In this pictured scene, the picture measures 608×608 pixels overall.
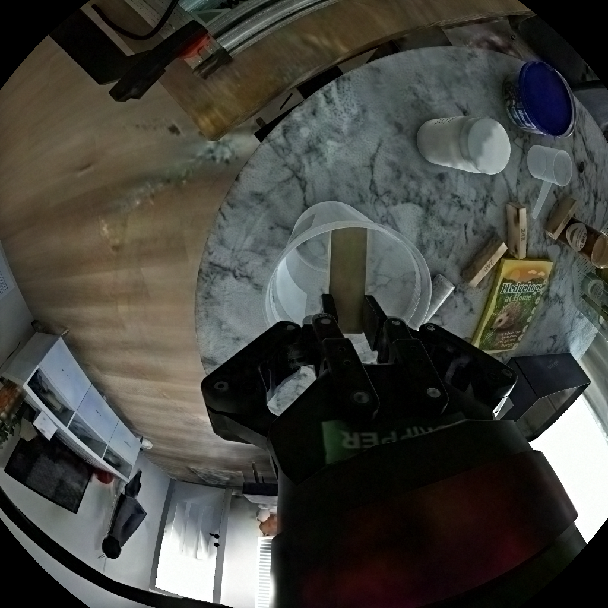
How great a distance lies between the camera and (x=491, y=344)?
1.213ft

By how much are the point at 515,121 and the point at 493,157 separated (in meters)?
0.154

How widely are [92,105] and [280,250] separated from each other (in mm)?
1296

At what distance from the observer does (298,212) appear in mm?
264

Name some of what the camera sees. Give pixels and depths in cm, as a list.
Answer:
- block (513,212): 23.4 cm
- white pill bottle (437,138): 17.1 cm
- small clear cup (555,171): 18.8 cm

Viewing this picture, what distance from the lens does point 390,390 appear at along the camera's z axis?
84 millimetres

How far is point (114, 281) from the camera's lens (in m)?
1.147

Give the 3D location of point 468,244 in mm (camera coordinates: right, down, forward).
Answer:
(214, -77, 279)

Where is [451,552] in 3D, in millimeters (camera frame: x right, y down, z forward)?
(20, 33, 18)

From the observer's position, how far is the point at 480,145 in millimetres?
134

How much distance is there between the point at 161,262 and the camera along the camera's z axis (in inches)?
43.13

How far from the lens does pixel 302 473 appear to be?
0.053m

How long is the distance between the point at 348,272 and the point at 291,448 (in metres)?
0.125

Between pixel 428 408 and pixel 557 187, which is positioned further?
pixel 557 187

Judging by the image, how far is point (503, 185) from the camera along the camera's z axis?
0.753 ft

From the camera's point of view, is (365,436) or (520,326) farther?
(520,326)

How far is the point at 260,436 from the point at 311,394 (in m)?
0.022

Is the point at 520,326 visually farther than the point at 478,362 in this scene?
Yes
